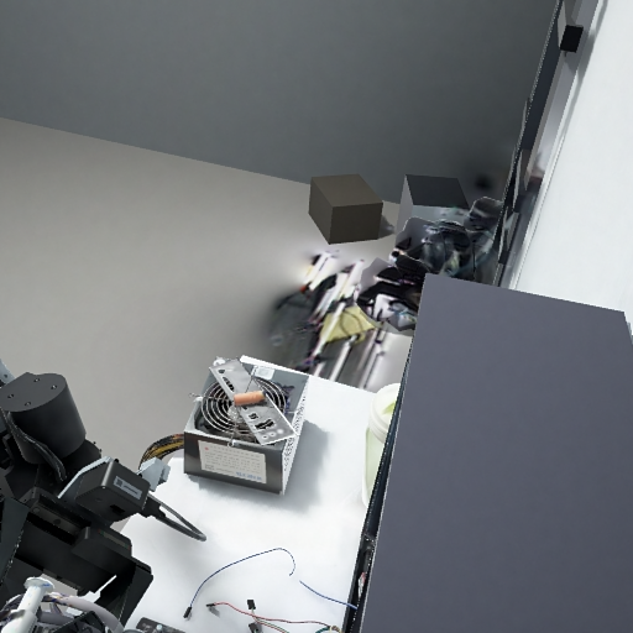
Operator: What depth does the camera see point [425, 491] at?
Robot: 395 mm
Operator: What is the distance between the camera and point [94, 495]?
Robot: 488 mm
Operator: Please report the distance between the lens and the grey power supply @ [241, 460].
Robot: 867 mm
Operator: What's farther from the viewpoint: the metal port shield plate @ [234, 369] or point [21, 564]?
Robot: the metal port shield plate @ [234, 369]
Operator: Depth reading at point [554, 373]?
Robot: 494 mm
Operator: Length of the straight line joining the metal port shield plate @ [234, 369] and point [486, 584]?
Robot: 643 mm
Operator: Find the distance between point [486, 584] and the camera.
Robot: 348 mm
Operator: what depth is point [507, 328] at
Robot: 536 mm
